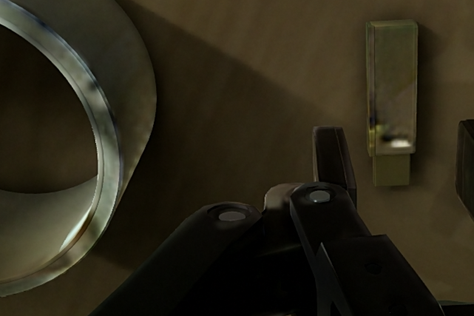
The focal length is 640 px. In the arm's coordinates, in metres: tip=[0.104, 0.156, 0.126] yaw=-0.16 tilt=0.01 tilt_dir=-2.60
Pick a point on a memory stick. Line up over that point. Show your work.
Memory stick: pixel (392, 105)
Spot straight below the gripper: (377, 106)
Gap right in the picture ≈ 0.005 m
Gap up in the picture ≈ 0.001 m
Picture right, in the arm's axes = (cos(yaw), sin(yaw)) = (cos(-0.16), sin(-0.16)) = (0.987, -0.159)
Picture up, in the arm's axes = (-sin(yaw), cos(yaw)) = (0.159, 0.987)
Move = gap right × picture right + gap up × picture up = 0.005 × (0.987, -0.159) + 0.001 × (0.159, 0.987) = (0.005, 0.000) m
Goal = tip + move = (0.104, 0.156) + (0.005, 0.000) = (0.109, 0.156) m
Length of the move = √(0.005² + 0.000²) = 0.005 m
Lined up before moving (within 0.02 m)? 0.005 < 0.02, so yes
